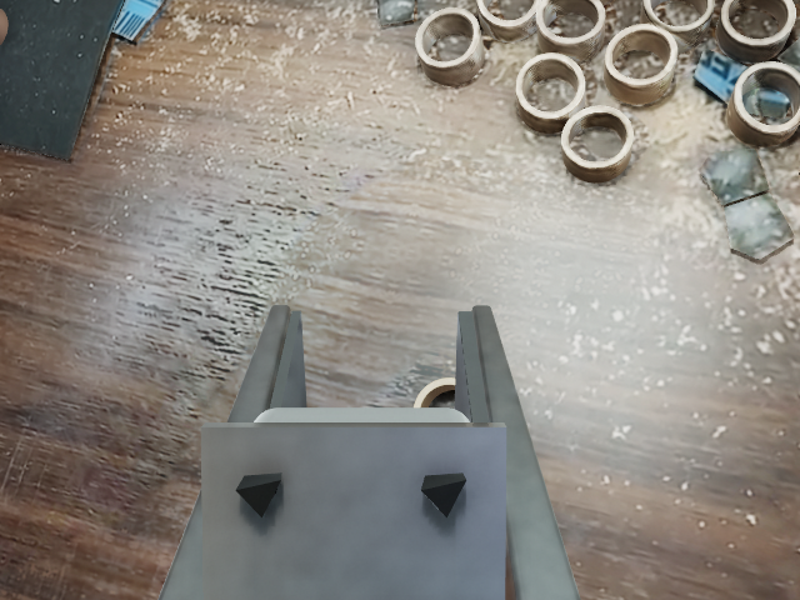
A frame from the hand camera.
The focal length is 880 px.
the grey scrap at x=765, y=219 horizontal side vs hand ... Right
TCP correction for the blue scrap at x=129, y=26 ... Left 9.1 cm, up 4.6 cm
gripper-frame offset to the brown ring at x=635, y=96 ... Right 7.4 cm, up 3.6 cm, forward 9.3 cm
